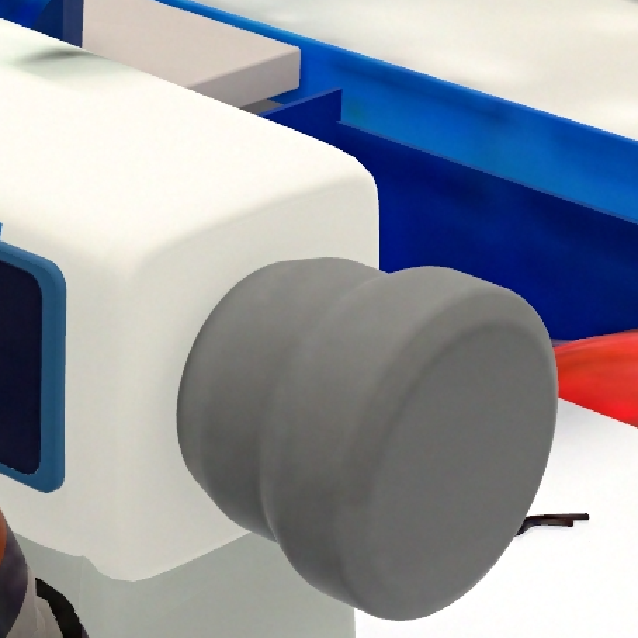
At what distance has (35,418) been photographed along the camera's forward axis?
0.869 meters

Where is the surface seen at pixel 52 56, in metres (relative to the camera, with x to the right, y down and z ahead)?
(-0.078, -0.077, 0.957)

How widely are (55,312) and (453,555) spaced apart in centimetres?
12.2

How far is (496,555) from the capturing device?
87.4 centimetres

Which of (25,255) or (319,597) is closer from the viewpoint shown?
(25,255)

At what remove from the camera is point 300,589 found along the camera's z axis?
94.4cm

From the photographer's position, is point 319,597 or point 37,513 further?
point 319,597

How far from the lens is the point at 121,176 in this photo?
87.4 centimetres

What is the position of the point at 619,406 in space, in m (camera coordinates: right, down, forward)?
(0.123, 0.036, 1.342)

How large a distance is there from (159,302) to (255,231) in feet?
0.124

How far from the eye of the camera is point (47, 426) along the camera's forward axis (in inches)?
34.16

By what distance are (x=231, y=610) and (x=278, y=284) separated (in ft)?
0.366

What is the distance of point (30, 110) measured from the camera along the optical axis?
915 millimetres

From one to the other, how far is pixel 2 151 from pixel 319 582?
149mm

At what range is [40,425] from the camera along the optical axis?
86.9 cm

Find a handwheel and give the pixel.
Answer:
(404, 432)

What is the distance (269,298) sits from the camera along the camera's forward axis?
855 mm

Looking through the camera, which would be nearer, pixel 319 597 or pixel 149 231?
pixel 149 231
